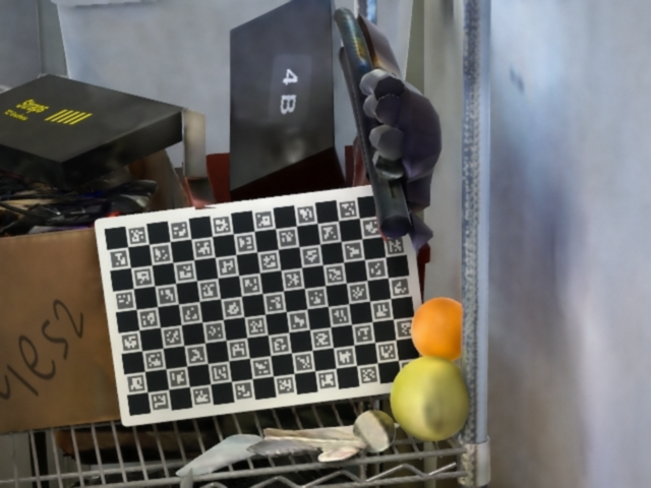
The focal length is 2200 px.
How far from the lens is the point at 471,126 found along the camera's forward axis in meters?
1.994

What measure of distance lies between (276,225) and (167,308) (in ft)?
0.432

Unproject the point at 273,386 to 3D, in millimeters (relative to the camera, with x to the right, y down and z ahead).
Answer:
(-51, 138, 2127)

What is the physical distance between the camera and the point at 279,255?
2.115 metres

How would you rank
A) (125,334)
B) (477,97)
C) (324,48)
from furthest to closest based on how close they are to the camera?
(324,48), (125,334), (477,97)

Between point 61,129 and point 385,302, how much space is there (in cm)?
37.6

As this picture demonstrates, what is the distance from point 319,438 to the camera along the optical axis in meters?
2.103

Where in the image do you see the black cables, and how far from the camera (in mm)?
[11, 182], 2257 mm

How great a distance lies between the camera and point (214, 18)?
2.519m

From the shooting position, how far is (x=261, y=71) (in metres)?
2.280

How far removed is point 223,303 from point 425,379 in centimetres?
20.9

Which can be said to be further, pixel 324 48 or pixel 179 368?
pixel 324 48

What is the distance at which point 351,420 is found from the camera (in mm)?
2880

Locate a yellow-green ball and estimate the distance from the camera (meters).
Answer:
(435, 414), 2.076 meters

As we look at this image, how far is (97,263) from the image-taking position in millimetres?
2131

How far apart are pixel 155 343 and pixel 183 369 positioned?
0.123ft

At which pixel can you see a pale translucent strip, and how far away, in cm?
[209,464], 208.0 cm

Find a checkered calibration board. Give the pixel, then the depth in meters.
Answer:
(324, 332), 2.125 meters

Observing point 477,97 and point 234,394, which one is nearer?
point 477,97

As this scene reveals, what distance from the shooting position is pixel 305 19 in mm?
2306

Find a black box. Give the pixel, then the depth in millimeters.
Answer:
[67, 151], 2145 millimeters

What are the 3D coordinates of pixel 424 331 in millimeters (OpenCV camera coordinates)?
(94, 84, 2097)
